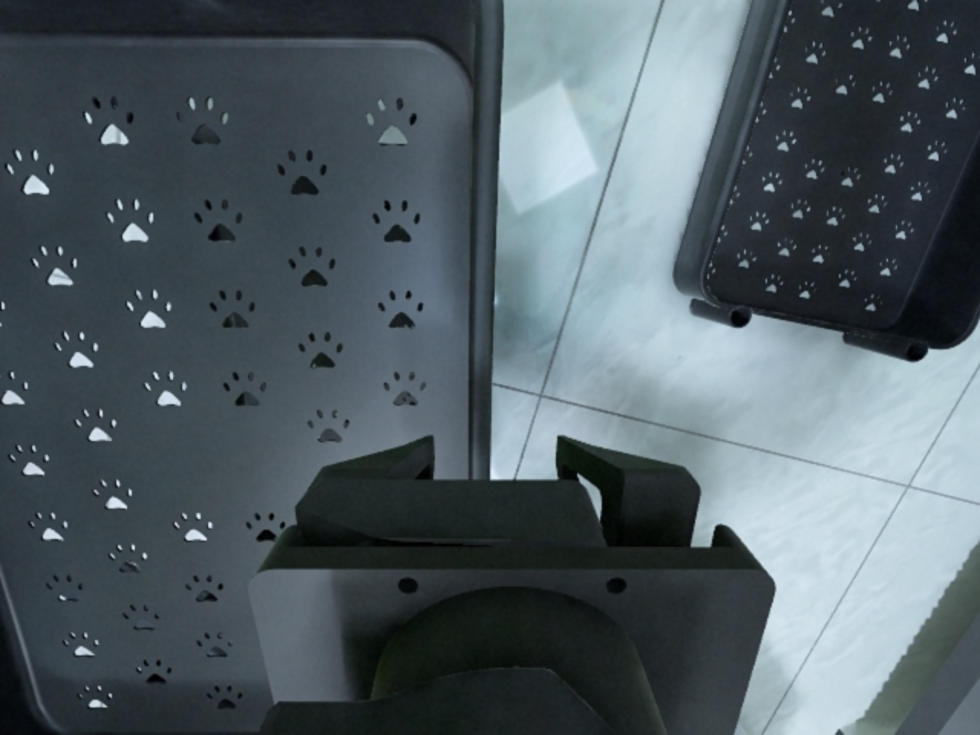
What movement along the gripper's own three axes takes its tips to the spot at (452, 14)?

I'd say 18 millimeters left, 174 millimeters up and 41 millimeters forward.

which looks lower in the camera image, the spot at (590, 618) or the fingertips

The spot at (590, 618) is lower in the camera image.

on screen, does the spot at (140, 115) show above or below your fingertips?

The spot at (140, 115) appears above the fingertips in the image.

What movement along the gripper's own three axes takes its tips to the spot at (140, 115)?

I'd say 179 millimeters left, 146 millimeters up and 78 millimeters forward.

